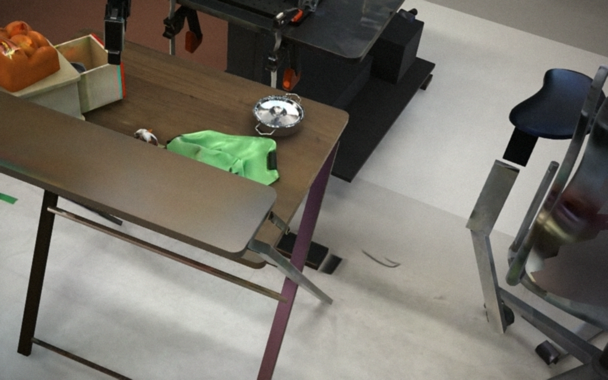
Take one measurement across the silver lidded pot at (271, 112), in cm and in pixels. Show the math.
Physical size ≈ 9.8 cm
Opposite edges: (252, 112), (302, 112)
Size in pixels = 302 - 252 = 50 px
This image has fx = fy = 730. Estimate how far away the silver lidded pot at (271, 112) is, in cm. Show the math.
Depth = focal length × physical size / size in pixels = 730 × 9.8 / 50 = 143.1 cm
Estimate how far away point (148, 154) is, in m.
1.161
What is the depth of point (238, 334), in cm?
192.5
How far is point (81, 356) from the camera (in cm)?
183.3
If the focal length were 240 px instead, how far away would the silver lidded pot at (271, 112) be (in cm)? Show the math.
Depth = focal length × physical size / size in pixels = 240 × 9.8 / 50 = 47.0 cm
